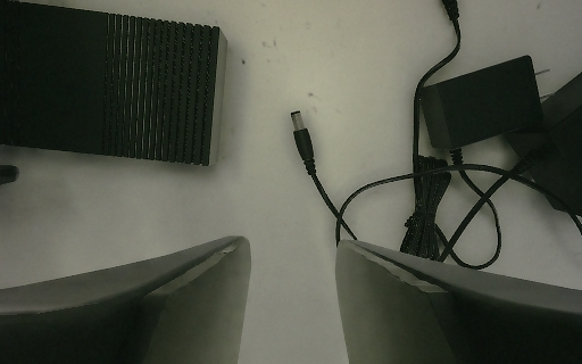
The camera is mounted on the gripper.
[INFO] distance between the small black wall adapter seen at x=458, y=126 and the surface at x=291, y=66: 0.092 metres
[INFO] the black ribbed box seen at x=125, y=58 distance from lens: 0.167 metres
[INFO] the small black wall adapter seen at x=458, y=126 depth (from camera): 0.180 metres
